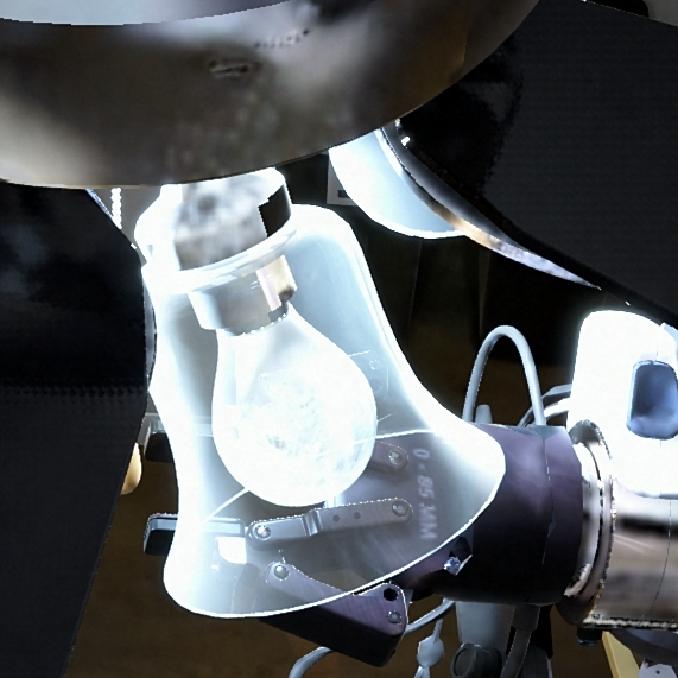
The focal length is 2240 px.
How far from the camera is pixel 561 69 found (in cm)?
67.4

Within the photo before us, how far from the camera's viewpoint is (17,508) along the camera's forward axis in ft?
1.916

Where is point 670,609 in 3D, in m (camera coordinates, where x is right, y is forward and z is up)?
(0.135, 0.918, -0.111)

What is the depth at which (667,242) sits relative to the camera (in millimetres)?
626

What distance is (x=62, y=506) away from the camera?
1.927 ft

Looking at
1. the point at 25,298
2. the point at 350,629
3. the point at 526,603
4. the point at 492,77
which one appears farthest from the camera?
the point at 526,603

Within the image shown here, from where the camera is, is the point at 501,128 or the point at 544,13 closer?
the point at 501,128

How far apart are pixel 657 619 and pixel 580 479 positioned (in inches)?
2.72

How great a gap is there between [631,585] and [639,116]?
0.966ft

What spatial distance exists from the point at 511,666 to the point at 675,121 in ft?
1.168

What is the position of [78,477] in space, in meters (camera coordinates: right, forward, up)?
(-0.069, 0.593, -0.037)

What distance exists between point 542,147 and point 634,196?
30 millimetres

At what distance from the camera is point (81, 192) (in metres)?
0.638

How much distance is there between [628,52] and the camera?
2.254 feet

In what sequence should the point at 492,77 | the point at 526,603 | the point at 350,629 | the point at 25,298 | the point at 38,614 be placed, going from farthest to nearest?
the point at 526,603
the point at 350,629
the point at 492,77
the point at 25,298
the point at 38,614

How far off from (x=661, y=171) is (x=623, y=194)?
0.018 meters

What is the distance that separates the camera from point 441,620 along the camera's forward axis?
111.0cm

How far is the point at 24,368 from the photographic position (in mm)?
605

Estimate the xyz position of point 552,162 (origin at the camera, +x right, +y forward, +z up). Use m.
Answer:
(0.061, 0.641, 0.051)

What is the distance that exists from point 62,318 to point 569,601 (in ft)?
1.265

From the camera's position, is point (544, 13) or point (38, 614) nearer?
point (38, 614)

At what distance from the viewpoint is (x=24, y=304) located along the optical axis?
0.615 meters

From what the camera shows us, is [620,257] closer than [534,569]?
Yes
